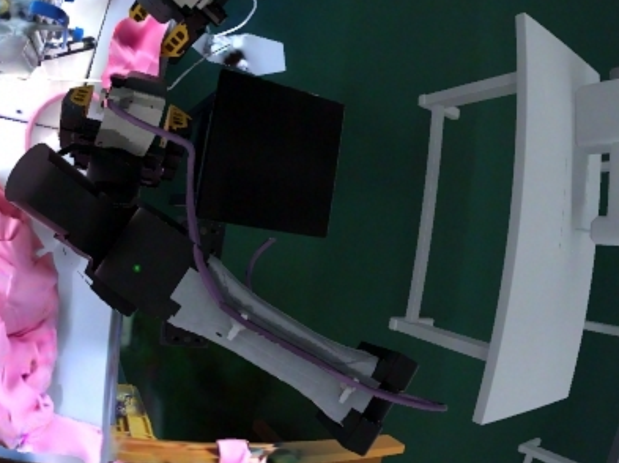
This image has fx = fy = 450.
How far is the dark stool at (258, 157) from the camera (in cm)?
111.6
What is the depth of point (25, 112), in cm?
59.8
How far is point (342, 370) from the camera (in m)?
0.328
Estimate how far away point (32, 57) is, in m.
0.434
